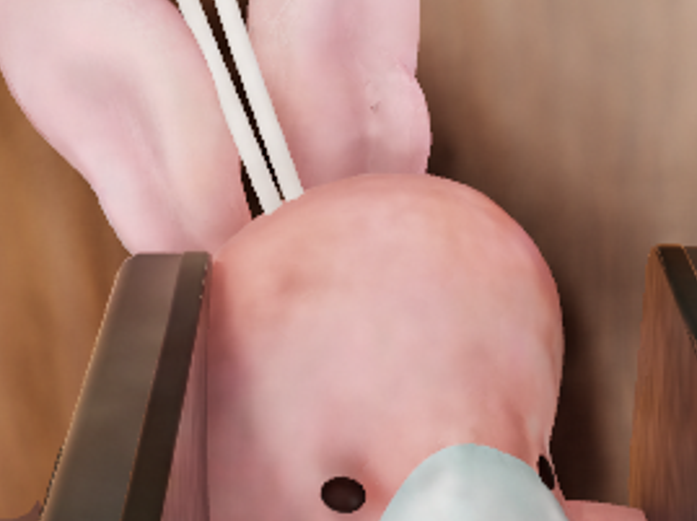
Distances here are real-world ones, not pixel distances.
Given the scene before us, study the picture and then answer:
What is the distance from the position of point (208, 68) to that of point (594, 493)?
0.052 m

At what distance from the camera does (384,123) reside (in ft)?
0.342

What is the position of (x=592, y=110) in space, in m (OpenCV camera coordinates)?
(0.019, -0.012, 0.108)

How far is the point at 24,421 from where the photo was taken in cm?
12.1

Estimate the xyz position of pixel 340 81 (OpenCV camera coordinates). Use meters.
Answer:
(-0.001, -0.013, 0.103)

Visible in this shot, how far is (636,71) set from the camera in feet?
0.350

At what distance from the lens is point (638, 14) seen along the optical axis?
10.5cm

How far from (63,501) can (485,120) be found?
48 mm

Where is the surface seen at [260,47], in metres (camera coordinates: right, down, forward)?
(-0.006, -0.015, 0.101)

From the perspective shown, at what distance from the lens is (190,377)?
0.281 feet

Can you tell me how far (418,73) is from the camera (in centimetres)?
10.7

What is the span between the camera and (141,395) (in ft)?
0.272

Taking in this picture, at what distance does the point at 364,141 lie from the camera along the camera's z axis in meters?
0.105

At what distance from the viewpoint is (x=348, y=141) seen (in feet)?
0.341
